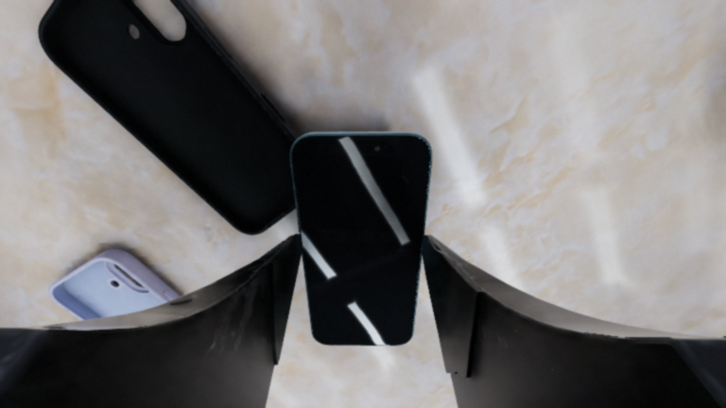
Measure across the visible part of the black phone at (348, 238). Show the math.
True size ≈ 7.0 cm
Endpoints: (299, 238), (423, 238)
Size in the image = 423 - 299 = 124 px
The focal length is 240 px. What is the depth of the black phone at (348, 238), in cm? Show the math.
Distance = focal length · true size / size in the image = 240 · 7.0 / 124 = 13.5 cm
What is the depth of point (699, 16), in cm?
13.7
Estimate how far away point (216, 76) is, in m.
0.14
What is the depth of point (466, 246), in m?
0.19
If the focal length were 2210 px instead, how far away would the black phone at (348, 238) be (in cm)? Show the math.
Distance = focal length · true size / size in the image = 2210 · 7.0 / 124 = 124.8 cm
